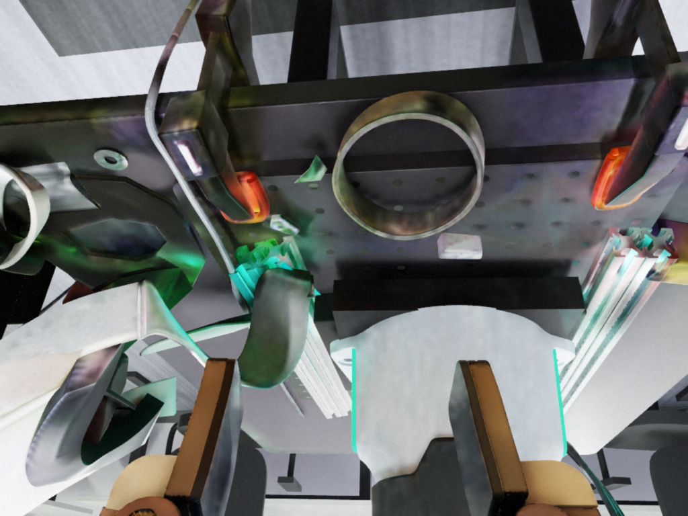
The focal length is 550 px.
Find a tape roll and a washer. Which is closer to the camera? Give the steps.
Tape roll: at (463, 127), depth: about 27.5 cm
Washer: at (123, 163), depth: about 33.5 cm
Depths: 27.5 < 33.5
Answer: tape roll
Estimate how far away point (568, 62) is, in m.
0.284
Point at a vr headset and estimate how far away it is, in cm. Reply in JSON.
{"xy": [71, 429], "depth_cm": 32.5}
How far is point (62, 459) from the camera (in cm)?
33.9
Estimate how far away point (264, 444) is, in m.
1.018
